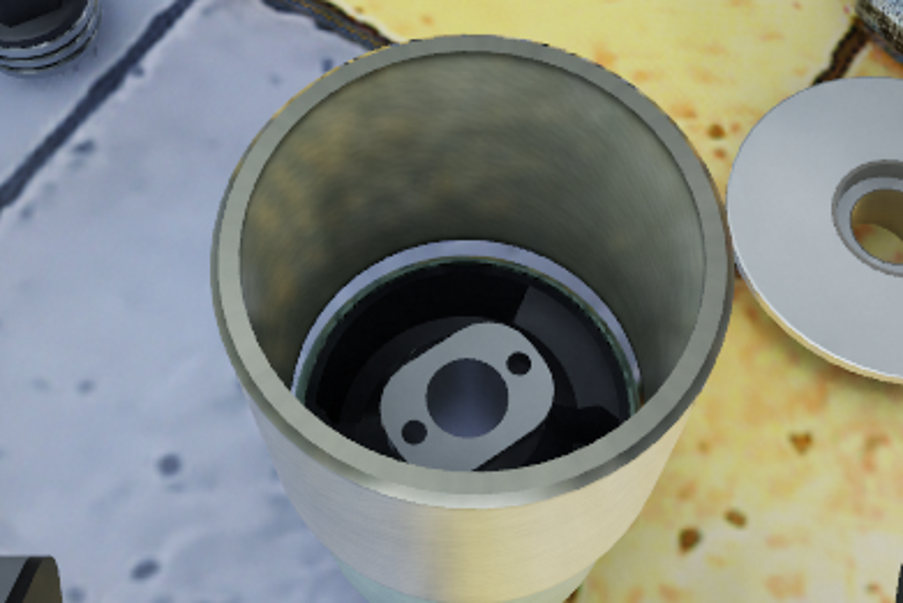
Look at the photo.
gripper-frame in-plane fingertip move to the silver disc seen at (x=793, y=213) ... 2.9 inches to the right and 0.6 inches down
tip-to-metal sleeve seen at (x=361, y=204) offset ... 0.7 inches to the left, 0.4 inches up and 3.3 inches forward
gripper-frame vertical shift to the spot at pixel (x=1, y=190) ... 0.9 inches down
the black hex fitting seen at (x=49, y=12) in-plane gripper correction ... 4.0 inches to the left and 0.7 inches up
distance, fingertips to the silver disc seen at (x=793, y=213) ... 6.5 inches
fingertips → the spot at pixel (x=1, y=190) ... 8.2 inches
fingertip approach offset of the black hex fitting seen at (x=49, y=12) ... 7.6 inches
